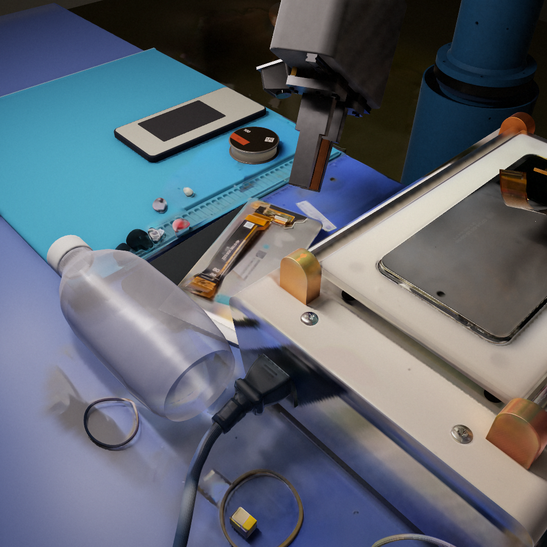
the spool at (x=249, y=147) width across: 2 inches
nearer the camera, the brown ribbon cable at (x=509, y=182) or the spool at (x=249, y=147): The brown ribbon cable
